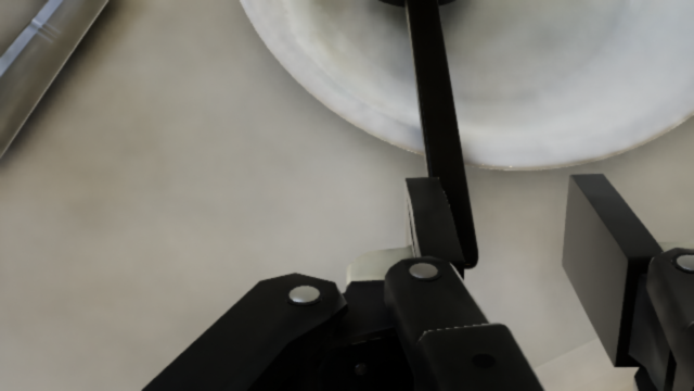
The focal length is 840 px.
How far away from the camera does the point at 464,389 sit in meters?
0.094

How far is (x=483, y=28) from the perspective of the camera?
22.5 centimetres

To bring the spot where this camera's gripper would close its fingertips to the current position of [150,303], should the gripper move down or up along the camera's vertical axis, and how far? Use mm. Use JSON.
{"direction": "down", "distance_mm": 22}

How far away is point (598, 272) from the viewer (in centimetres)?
15.2

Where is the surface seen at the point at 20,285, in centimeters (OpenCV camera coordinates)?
(-8.1, 2.2, 20.7)

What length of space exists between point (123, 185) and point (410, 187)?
0.282 feet

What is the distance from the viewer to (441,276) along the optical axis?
4.97 inches

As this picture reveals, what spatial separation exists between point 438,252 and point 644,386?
0.040m

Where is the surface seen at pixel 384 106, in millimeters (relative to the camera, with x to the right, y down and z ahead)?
(9, -20, 194)

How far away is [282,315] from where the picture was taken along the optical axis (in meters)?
0.117

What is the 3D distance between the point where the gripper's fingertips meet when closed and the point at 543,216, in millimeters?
46

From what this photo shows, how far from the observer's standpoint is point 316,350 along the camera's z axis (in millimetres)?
117

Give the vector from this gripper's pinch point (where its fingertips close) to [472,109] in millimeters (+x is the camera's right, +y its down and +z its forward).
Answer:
(0, -27, 41)

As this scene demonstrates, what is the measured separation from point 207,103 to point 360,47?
0.043 m

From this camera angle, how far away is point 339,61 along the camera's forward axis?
0.208 meters

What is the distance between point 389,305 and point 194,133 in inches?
4.32

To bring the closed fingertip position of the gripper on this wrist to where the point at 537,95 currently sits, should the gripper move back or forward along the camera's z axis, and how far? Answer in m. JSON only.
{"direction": "forward", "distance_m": 0.045}

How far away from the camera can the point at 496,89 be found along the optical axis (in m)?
0.220

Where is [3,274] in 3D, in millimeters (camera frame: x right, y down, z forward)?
(-85, 20, 208)

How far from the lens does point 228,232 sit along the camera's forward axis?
8.36 inches

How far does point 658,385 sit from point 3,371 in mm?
149

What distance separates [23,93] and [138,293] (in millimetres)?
59
